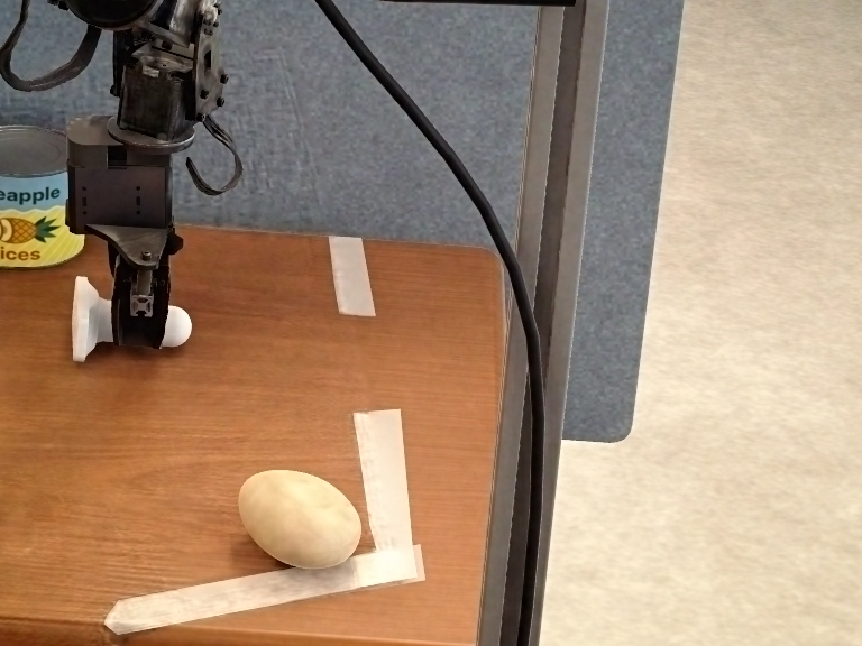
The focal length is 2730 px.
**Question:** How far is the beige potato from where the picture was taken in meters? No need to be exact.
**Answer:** Approx. 1.10 m

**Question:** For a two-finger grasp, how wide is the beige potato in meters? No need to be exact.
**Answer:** Approx. 0.05 m

